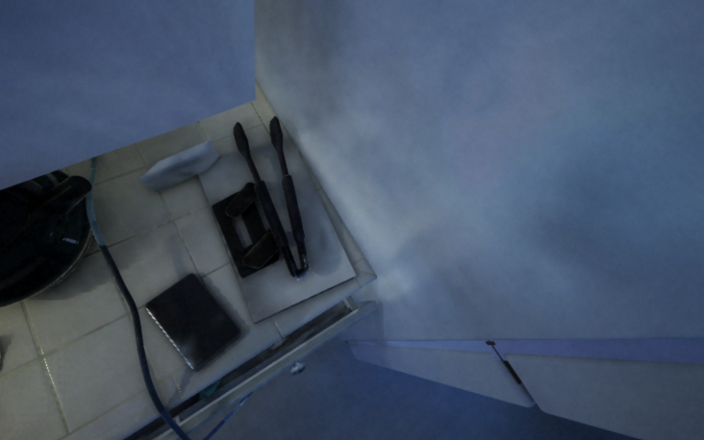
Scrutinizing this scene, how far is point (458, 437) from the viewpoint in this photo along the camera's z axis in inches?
52.04

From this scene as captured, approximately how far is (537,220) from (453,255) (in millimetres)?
113

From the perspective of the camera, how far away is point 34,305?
0.440 meters

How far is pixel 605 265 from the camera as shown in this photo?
0.617ft

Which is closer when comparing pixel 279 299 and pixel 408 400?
pixel 279 299

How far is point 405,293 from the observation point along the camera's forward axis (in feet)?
1.557

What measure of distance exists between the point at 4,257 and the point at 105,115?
0.233m

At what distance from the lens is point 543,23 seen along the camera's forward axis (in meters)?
0.160

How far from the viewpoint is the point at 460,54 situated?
20.9cm

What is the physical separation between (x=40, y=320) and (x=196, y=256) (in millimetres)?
215

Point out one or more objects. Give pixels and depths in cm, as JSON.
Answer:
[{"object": "thin rectangular slab", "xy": [173, 308], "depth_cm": 46.4}]

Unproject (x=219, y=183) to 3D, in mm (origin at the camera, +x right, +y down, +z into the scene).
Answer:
(-236, -65, 549)

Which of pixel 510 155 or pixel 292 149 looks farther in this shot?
pixel 292 149

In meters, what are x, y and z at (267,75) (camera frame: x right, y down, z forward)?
(-0.155, -0.266, 0.570)

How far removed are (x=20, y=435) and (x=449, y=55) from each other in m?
0.652

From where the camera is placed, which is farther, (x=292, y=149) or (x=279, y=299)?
(x=292, y=149)

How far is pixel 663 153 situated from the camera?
0.466 ft

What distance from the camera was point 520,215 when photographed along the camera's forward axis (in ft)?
0.739
